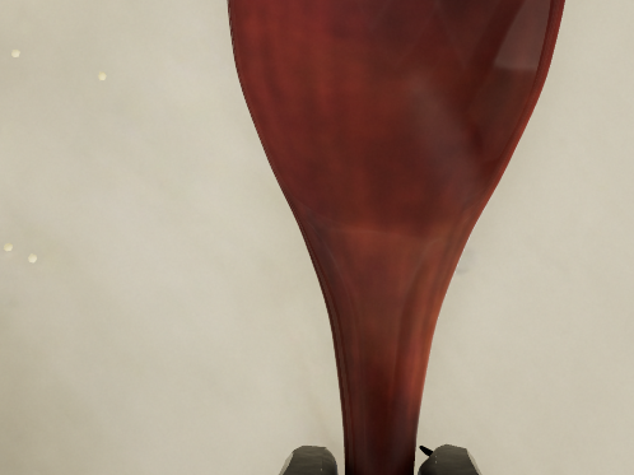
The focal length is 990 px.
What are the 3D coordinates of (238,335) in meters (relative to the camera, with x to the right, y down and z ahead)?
(-0.014, 0.017, 0.177)

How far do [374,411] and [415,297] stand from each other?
1.4cm

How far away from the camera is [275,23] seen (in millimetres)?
126

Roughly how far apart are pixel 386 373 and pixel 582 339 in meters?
0.066

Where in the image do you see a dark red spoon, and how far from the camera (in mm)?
(382, 144), 126 mm

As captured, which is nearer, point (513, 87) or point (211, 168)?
point (513, 87)

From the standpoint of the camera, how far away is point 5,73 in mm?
183

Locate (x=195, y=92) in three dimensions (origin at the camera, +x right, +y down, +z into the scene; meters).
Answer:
(-0.022, -0.026, 0.180)

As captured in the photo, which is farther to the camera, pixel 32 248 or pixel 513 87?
pixel 32 248

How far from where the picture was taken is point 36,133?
182 millimetres

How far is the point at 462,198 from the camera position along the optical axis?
0.120m

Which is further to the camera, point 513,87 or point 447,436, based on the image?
point 447,436

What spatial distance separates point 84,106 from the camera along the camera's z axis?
18.1 centimetres

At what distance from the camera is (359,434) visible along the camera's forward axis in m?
0.117

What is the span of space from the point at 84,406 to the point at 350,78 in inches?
3.33

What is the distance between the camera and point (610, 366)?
0.171 m

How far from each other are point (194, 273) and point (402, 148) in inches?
2.54

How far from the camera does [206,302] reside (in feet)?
0.582
